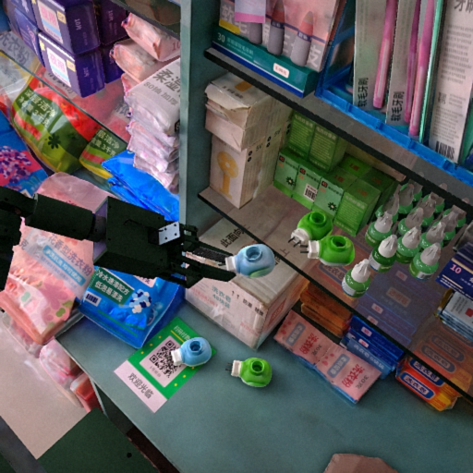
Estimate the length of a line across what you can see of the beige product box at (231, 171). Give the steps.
Physical span ≈ 9.1 cm
Endpoints: (210, 170), (260, 173)
Span in pixels = √((260 - 210)² + (173 - 170)²) = 50 px
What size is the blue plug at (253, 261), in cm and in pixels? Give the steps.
Physical span ≈ 7.8 cm
Endpoints: (227, 270), (274, 255)
Span in pixels = √((274 - 227)² + (270 - 255)²) = 49 px
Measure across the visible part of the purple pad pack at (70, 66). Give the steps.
Physical span ≈ 14.4 cm
Endpoints: (43, 58), (103, 77)
Span in pixels = √((103 - 43)² + (77 - 58)²) = 63 px
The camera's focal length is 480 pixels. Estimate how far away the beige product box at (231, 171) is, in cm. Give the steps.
Depth = focal length · physical span / span in pixels = 480 · 9.1 / 50 = 87.4 cm
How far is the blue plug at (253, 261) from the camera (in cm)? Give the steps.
Depth = focal length · physical span / span in pixels = 480 · 7.8 / 49 = 76.4 cm
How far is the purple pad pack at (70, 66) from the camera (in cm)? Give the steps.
Depth = focal length · physical span / span in pixels = 480 · 14.4 / 63 = 109.7 cm
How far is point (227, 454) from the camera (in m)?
0.869
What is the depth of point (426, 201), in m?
0.837
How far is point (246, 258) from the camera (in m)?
0.760
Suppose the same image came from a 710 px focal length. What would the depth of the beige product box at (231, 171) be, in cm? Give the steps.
Depth = focal length · physical span / span in pixels = 710 · 9.1 / 50 = 129.2 cm
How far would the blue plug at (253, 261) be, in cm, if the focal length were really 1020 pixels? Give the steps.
Depth = focal length · physical span / span in pixels = 1020 · 7.8 / 49 = 162.4 cm
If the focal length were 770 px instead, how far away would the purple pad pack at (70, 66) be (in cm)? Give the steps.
Depth = focal length · physical span / span in pixels = 770 · 14.4 / 63 = 176.0 cm
